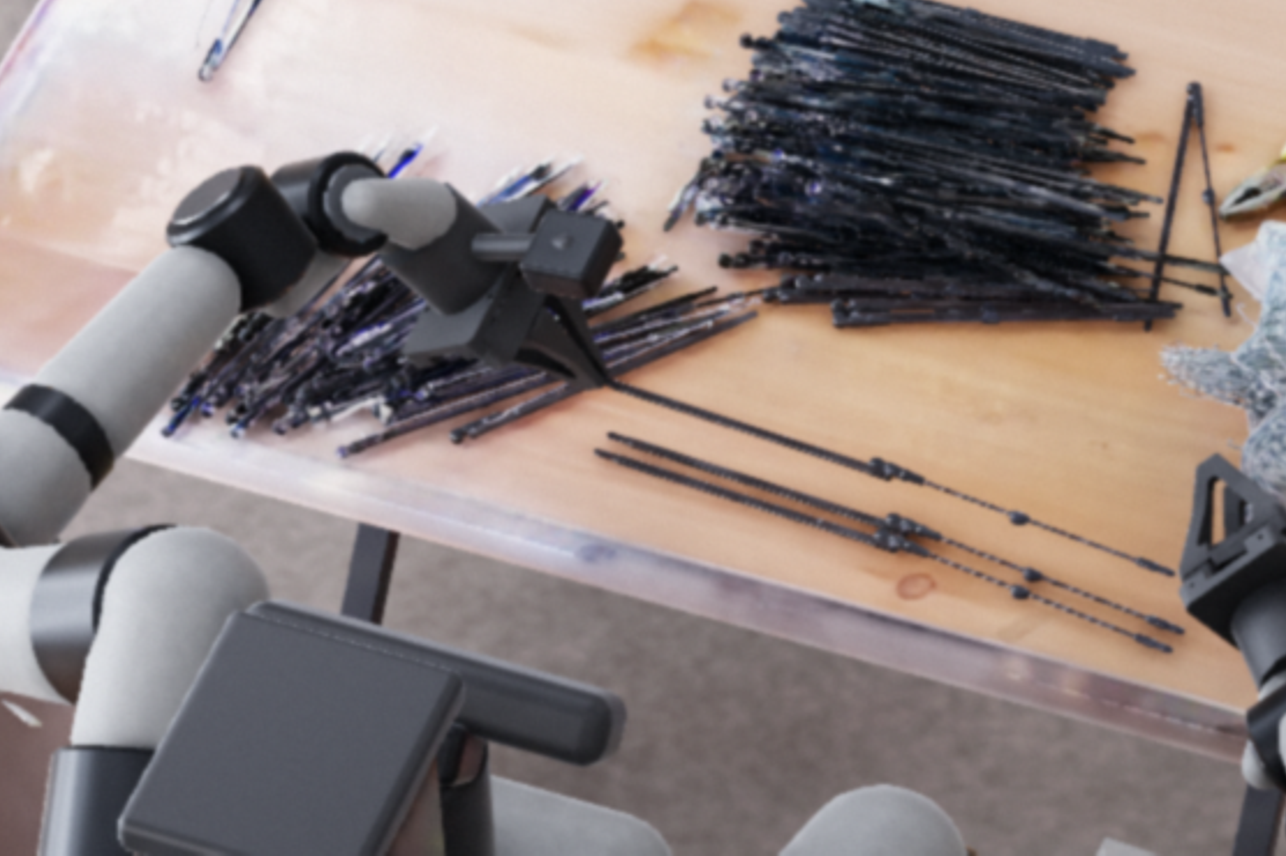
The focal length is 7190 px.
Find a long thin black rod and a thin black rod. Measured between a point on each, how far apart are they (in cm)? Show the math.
Long thin black rod: pixel (880, 463), depth ≈ 390.2 cm
Thin black rod: pixel (889, 139), depth ≈ 410.0 cm
Gap in the image plane ≈ 17.1 cm
Depth gap = 410.0 − 390.2 = 19.8 cm
Straight-line distance = √(gap in the image plane² + depth gap²) = √(17.1² + 19.8²) = 26.2 cm
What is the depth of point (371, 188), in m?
3.82
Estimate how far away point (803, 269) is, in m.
4.08
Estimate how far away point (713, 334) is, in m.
4.06
